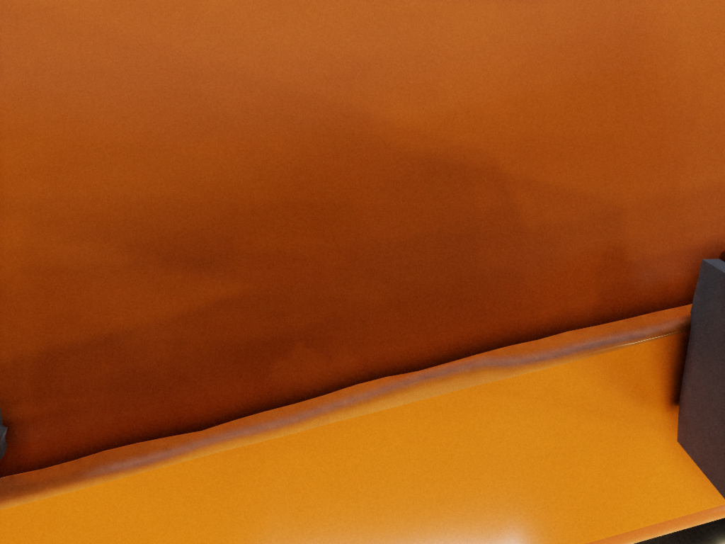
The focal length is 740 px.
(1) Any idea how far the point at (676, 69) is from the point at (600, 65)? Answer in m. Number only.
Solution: 0.011
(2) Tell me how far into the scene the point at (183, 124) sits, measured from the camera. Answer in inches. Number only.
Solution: 3.8
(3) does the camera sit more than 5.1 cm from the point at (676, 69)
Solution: yes
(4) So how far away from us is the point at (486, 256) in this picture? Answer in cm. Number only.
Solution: 10.1
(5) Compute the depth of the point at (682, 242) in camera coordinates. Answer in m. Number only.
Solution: 0.103
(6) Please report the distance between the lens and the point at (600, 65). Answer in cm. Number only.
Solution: 10.1
